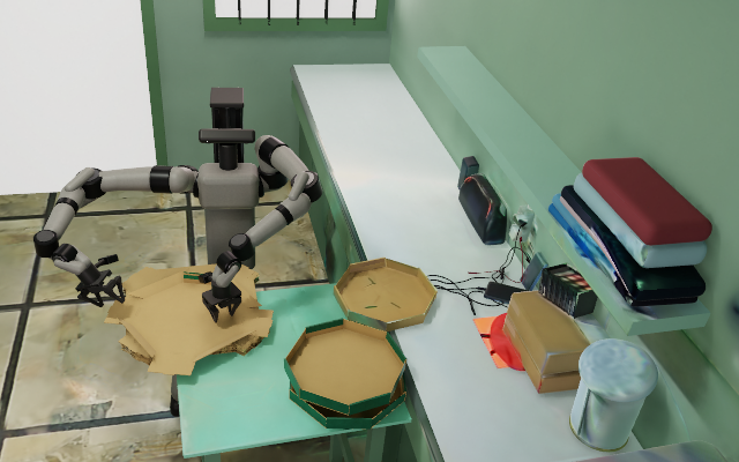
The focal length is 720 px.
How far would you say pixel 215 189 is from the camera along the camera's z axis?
7.756 ft

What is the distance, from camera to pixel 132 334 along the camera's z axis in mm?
2081

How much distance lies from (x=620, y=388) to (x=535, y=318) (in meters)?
0.375

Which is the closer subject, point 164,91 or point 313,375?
point 313,375

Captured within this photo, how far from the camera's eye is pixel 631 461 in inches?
61.33

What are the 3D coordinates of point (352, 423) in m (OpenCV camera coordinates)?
(-0.045, 0.511, 1.919)

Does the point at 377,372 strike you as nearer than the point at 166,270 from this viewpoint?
Yes

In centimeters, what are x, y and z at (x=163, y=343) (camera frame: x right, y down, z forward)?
(-59.7, 32.6, 209.1)

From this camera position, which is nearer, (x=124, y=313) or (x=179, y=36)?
(x=124, y=313)

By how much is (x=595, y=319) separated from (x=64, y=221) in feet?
5.183

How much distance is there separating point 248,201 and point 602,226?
118.2 centimetres

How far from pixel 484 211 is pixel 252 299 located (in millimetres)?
924

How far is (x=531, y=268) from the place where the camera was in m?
2.435

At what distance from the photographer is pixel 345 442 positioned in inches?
97.67

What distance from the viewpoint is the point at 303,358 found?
206.5 centimetres

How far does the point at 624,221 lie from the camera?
1.649m

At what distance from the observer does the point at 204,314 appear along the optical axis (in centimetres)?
220.6
